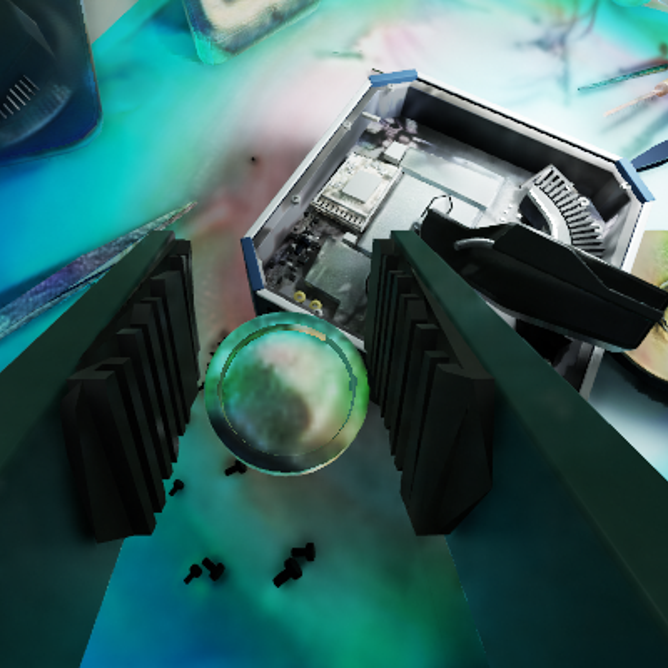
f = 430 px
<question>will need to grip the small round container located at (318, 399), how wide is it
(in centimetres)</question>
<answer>3.1</answer>
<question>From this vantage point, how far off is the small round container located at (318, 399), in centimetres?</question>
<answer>8.5</answer>
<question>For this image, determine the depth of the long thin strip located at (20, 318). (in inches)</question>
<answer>7.0</answer>
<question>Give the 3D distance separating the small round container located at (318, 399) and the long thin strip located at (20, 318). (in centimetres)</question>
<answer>15.4</answer>
